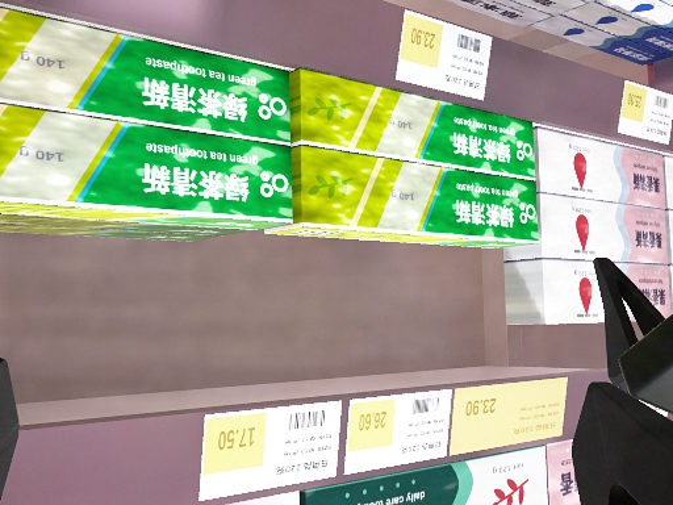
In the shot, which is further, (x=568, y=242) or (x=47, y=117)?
(x=568, y=242)

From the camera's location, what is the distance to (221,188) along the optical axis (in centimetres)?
42.6

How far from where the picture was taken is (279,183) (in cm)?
45.1

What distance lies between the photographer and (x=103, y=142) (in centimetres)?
38.6

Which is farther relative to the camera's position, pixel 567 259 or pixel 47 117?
pixel 567 259

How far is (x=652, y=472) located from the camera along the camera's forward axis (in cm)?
9.3

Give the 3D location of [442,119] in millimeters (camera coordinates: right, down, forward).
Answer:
(71, -90, 533)

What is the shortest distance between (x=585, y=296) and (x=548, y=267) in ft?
0.17

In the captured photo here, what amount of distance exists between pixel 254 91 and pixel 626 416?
0.37 meters

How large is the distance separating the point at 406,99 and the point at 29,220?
24.3 centimetres

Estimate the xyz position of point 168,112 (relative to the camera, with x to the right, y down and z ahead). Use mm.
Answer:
(-87, -73, 411)

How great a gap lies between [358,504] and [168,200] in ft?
0.68

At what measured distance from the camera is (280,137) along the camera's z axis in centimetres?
45.5

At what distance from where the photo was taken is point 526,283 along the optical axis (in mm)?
615

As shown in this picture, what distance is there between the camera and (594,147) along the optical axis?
0.66 meters

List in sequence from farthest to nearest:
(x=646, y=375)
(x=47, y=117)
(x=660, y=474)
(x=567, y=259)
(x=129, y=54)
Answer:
(x=567, y=259), (x=129, y=54), (x=47, y=117), (x=646, y=375), (x=660, y=474)

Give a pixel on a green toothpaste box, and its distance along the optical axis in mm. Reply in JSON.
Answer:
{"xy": [447, 197], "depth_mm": 529}

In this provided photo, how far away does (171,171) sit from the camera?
408mm
